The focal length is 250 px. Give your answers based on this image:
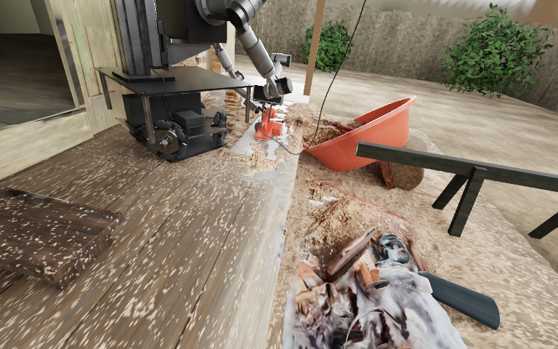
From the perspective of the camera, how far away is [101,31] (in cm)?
120.0

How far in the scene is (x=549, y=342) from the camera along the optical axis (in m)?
0.769

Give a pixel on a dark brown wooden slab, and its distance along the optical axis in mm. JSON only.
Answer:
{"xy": [38, 240], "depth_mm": 568}

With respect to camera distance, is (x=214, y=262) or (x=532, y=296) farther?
(x=532, y=296)

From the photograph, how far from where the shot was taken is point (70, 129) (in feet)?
3.620

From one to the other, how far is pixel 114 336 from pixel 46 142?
3.020 ft

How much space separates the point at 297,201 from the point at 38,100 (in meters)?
1.344

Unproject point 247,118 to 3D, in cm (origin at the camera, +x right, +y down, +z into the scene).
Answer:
(-15.5, -27.6, 121.8)

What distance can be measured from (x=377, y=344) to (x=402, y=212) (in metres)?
0.666

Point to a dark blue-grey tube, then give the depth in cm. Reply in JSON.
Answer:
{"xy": [452, 293], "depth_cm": 82.2}

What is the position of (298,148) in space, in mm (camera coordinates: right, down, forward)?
(112, -145, 1393)

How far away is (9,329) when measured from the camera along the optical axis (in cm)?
49.0

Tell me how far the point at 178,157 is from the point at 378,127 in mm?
968

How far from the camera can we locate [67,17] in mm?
1029

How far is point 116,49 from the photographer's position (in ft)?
4.296

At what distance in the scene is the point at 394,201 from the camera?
1.314 metres

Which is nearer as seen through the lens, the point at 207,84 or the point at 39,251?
the point at 39,251

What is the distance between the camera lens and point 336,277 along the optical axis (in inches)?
35.96

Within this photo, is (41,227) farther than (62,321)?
Yes
